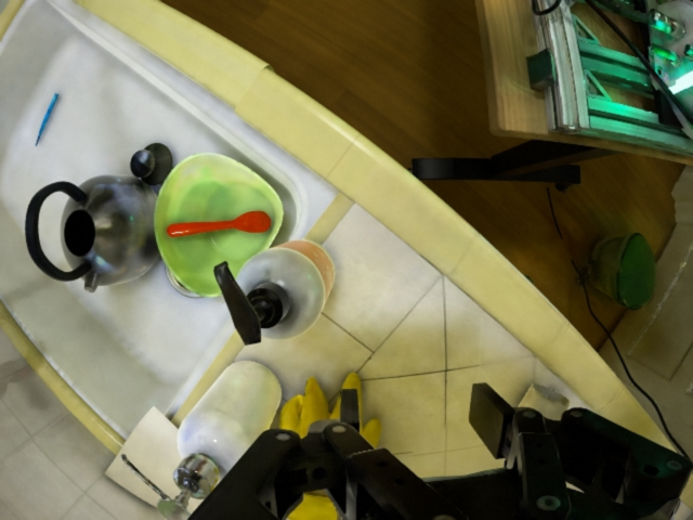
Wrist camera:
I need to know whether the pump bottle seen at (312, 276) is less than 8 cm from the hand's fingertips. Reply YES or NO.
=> NO
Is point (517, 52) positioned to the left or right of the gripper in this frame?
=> Right
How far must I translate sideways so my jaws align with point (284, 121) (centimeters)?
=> Left 9.1 cm
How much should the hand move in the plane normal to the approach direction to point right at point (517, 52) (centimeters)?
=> Right 17.5 cm and up 31.2 cm
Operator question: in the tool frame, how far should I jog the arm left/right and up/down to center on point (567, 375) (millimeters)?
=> Right 239 mm and down 76 mm
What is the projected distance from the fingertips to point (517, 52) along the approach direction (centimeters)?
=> 18.7 cm
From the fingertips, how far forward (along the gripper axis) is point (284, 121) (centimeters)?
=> 17.9 cm
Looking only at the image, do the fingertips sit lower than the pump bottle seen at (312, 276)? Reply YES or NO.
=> YES
